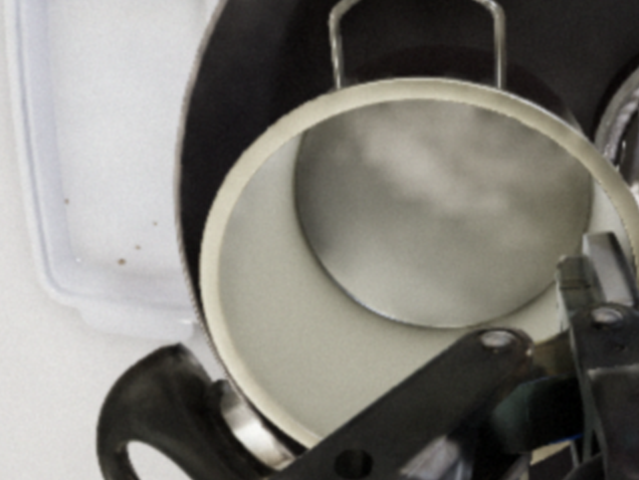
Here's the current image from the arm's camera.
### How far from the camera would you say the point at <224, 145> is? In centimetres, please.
The distance between the lens and the point at <224, 145> is 22.3 cm.

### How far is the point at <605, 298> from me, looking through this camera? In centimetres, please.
Relative to the camera, the point at <605, 298> sits at a depth of 12.5 cm.

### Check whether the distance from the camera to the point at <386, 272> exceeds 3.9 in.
yep

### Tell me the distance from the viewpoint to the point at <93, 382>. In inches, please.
The range from the camera to the point at <93, 382> is 14.8 in.

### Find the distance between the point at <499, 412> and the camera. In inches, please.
The camera sees the point at <499, 412> at a depth of 4.4 in.

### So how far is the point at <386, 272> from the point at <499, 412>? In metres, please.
From the point at <386, 272> to the point at <499, 412> it is 0.114 m.

